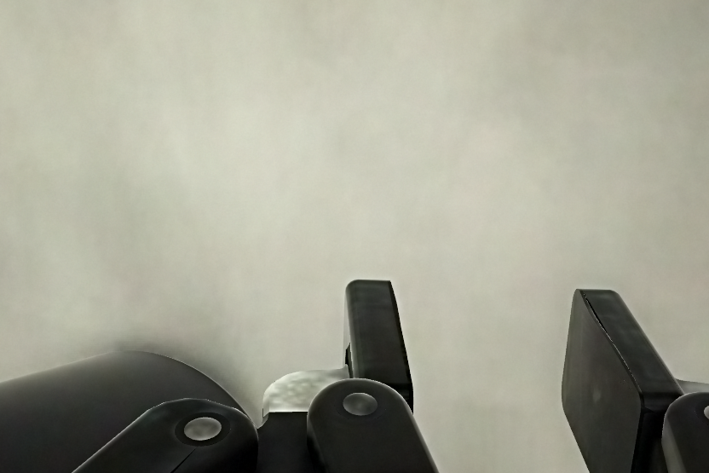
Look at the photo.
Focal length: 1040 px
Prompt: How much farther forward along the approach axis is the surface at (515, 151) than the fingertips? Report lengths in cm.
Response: 6.8 centimetres.

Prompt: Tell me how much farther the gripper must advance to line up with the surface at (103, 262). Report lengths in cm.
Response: 9.9 centimetres.

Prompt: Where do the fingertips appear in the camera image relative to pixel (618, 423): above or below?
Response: Above.

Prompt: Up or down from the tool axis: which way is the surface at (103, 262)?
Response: Down.

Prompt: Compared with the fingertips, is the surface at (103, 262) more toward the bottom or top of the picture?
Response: Top.

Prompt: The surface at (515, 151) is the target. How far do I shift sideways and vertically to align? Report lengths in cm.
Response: Right: 1.8 centimetres, up: 1.2 centimetres.

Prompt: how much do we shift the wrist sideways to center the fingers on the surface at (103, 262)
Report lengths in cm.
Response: Left: 8.2 centimetres.

